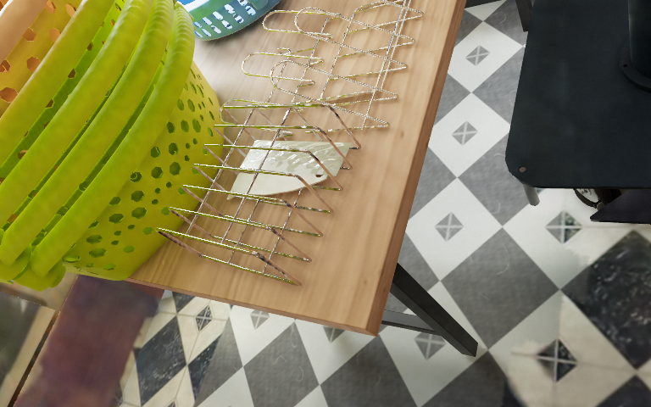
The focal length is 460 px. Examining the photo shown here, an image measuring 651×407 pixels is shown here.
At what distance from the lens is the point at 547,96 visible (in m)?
0.879

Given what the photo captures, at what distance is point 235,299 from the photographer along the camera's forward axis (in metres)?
0.369

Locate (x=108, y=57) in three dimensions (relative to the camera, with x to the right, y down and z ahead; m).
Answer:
(-0.152, -0.102, 0.324)

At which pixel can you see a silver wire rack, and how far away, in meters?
(347, 110), 0.372 meters

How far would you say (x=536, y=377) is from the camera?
2.870 feet

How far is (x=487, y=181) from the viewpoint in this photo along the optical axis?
1.134m

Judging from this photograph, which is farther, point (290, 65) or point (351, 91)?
point (290, 65)

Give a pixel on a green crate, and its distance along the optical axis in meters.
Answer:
(157, 111), 0.359 meters

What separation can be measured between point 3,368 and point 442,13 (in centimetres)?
129.6

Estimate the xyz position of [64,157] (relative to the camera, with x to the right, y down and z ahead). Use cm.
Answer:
(-19.5, -3.5, 34.6)

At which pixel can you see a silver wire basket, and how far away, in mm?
[268,262], 307 mm

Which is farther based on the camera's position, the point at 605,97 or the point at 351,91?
the point at 605,97

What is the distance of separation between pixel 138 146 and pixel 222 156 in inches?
5.13

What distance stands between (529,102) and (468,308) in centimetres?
44.5

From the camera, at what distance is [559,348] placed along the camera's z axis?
34.60 inches

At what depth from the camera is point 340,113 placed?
0.416 m

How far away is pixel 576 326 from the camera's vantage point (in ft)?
2.895

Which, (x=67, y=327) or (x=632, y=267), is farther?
(x=67, y=327)

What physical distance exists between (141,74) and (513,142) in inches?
28.17

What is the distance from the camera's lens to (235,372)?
1.240 m
